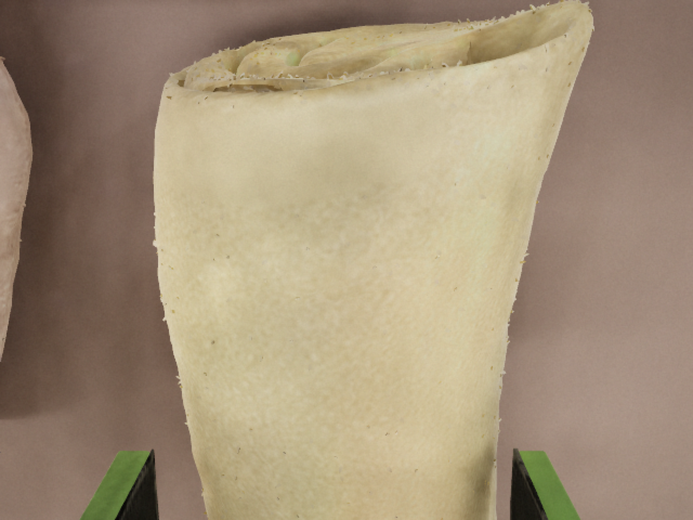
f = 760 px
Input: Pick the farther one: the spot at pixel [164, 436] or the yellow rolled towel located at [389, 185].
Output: It's the spot at pixel [164, 436].
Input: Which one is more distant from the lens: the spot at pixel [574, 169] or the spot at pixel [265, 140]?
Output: the spot at pixel [574, 169]
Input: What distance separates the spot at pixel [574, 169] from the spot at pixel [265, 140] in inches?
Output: Somewhere around 5 inches.
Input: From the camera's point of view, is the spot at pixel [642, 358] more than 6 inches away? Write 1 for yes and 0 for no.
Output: 1
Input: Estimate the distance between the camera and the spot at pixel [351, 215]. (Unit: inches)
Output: 5 inches.
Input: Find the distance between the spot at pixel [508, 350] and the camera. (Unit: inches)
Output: It's 10 inches away.
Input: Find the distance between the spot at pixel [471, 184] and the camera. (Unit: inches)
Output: It's about 5 inches away.
